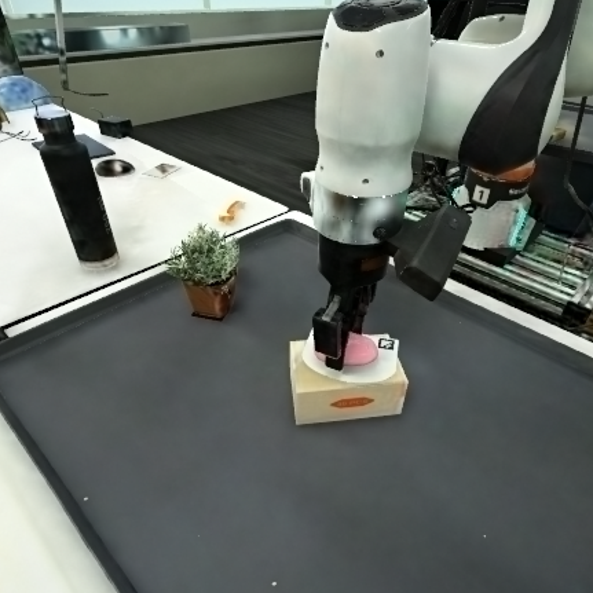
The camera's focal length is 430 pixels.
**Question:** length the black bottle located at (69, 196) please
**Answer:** 23.5 cm

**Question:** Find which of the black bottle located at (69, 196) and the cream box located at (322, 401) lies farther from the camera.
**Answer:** the black bottle

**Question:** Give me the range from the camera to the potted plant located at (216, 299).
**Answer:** 65.6 cm

